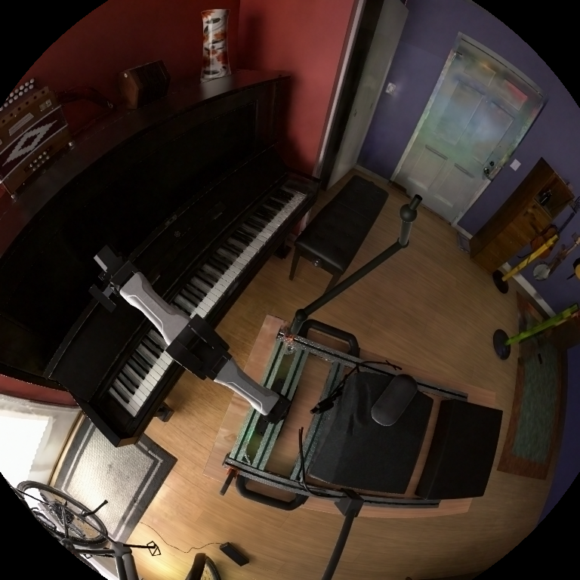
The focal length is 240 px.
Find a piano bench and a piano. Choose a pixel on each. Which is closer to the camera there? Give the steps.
Piano bench: at (367, 201), depth ≈ 159.3 cm
Piano: at (264, 170), depth ≈ 102.6 cm
Compare the depths: 102.6 < 159.3
Closer to the camera: piano
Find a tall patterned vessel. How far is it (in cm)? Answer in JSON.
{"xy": [217, 66], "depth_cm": 64.4}
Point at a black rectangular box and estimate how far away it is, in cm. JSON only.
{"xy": [449, 474], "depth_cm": 52.6}
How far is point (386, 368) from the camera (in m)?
0.750
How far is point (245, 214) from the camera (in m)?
1.000
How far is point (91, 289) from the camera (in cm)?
46.5
